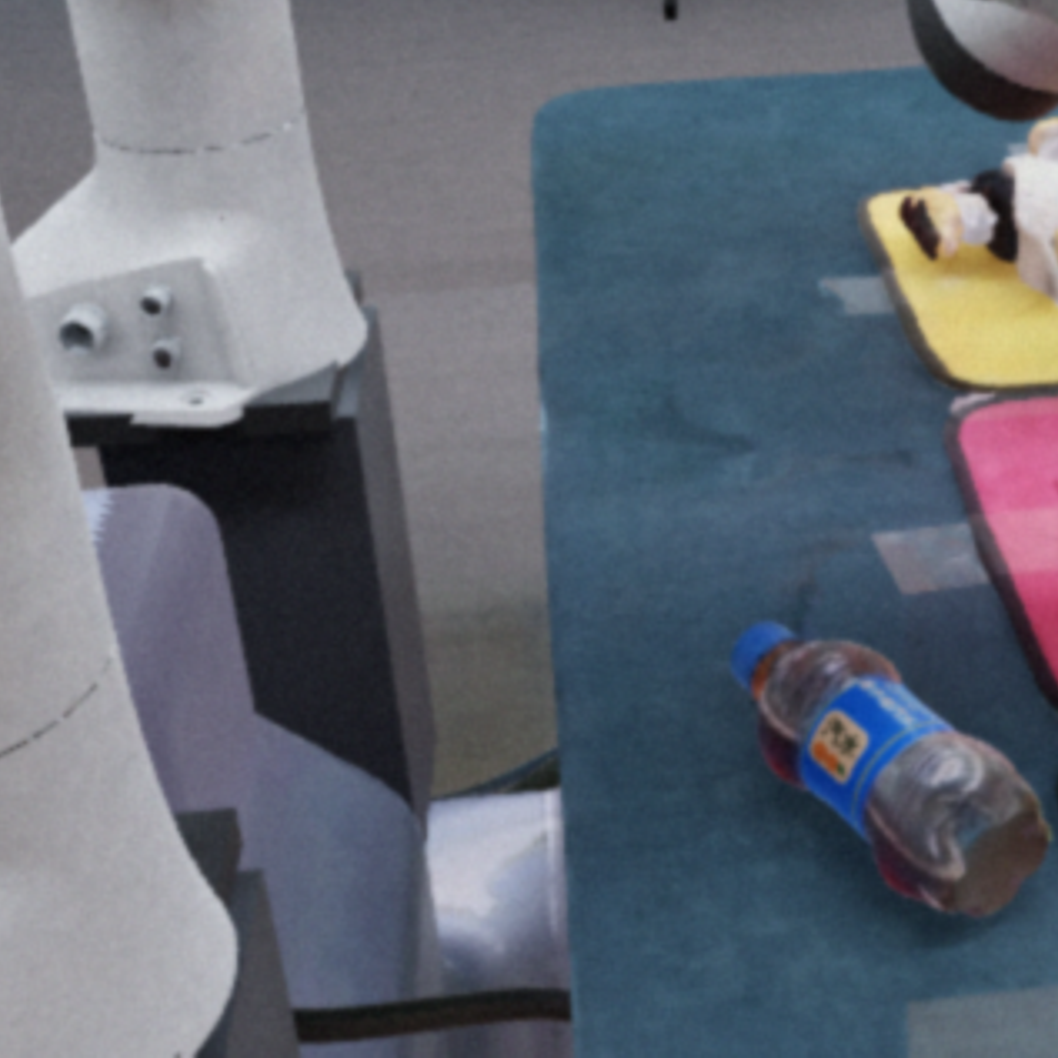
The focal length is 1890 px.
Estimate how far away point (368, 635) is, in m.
1.11
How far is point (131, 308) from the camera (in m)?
1.01
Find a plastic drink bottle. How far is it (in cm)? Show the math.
Location: (919, 802)
Opposite edges: (845, 820), (942, 720)
Apparent size = √((942 - 845)² + (820 - 720)²) = 139 px
Real size ≈ 5.2 cm
Distance = focal length × real size / apparent size = 1890 × 5.2 / 139 = 70.7 cm
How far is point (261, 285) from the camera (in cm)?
101.7
